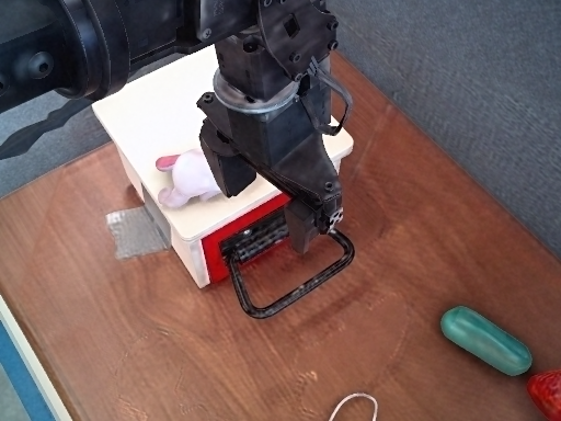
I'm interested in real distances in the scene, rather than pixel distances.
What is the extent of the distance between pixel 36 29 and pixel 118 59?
2.3 cm

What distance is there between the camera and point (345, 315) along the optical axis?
496 mm

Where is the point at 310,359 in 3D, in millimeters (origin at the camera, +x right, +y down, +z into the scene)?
(24, 116, 478)

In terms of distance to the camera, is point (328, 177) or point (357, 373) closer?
point (328, 177)

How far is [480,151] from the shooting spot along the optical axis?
55.1cm

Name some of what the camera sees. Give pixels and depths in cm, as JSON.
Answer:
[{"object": "plush toy", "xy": [193, 170], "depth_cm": 41.1}, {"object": "teal capsule", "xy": [465, 327], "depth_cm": 46.7}]

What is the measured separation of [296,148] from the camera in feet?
1.026

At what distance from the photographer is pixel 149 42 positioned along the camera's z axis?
7.96 inches

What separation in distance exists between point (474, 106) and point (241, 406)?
0.313 metres

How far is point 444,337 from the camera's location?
1.600ft

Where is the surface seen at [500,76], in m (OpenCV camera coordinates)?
(0.173, -0.105, 0.481)

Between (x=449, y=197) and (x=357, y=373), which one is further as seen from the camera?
(x=449, y=197)

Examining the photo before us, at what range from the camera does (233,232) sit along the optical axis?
0.457 m

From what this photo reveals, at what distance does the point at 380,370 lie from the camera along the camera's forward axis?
1.556 feet

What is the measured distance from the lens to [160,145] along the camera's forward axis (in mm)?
455

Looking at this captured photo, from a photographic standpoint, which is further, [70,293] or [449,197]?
[449,197]

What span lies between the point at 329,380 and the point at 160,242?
18.3 cm

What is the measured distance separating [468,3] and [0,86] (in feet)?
1.287
